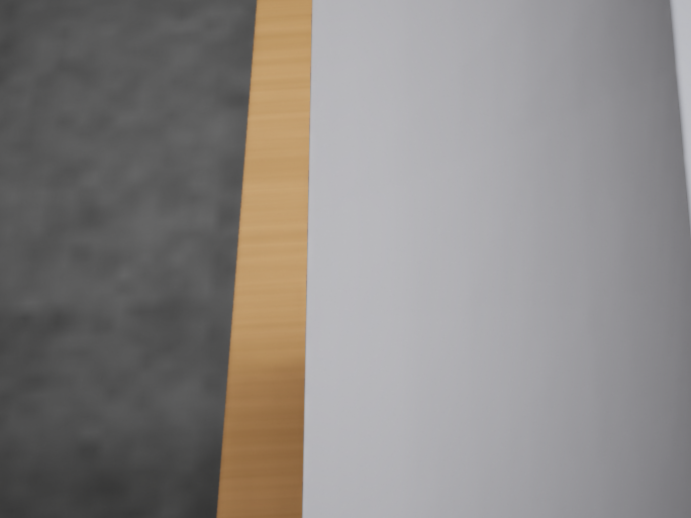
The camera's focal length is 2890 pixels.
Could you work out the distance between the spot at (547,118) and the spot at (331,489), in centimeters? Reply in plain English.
Estimated: 9.5 cm.
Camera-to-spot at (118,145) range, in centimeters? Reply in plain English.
Approximately 186.2 cm.
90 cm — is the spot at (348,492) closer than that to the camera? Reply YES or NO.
YES.
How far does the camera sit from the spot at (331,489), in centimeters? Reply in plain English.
The spot at (331,489) sits about 58.3 cm away.
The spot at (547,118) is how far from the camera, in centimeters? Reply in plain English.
About 61.7 cm.
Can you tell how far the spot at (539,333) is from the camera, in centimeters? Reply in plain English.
Depth: 58.3 cm.
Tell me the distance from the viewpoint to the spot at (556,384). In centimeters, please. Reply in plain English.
It's roughly 57.3 cm from the lens.
